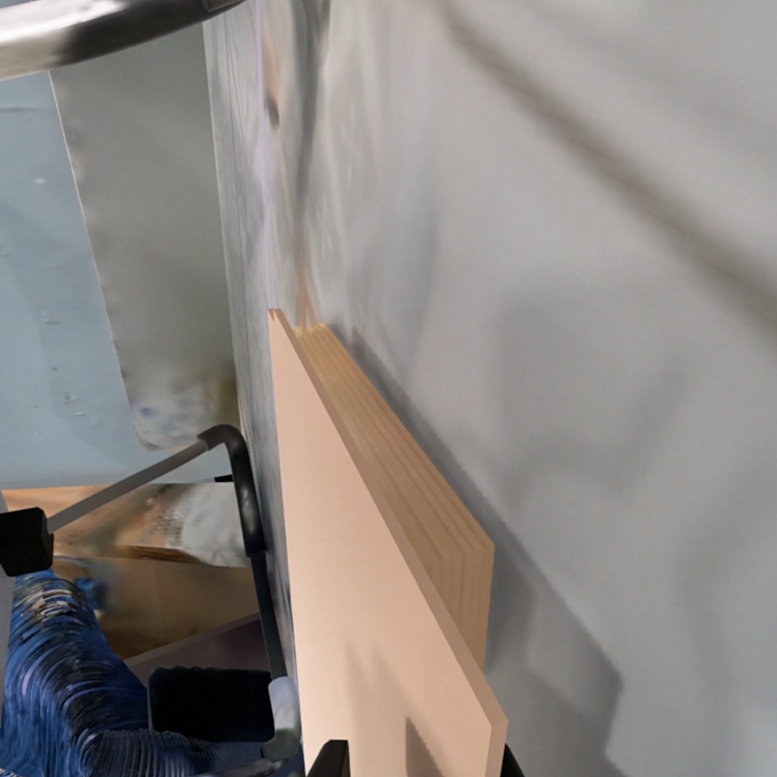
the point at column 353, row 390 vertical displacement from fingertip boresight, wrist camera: 1.8 centimeters up.
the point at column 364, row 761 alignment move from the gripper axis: 1.1 centimeters to the left / 4.3 centimeters down.
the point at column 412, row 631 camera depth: 9.3 centimeters.
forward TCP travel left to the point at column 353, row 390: 9.8 centimeters.
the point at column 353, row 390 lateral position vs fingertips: 1.7 centimeters to the left.
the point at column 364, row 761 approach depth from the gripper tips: 3.4 centimeters.
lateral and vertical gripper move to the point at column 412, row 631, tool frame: 0.1 centimeters to the left / 2.1 centimeters up.
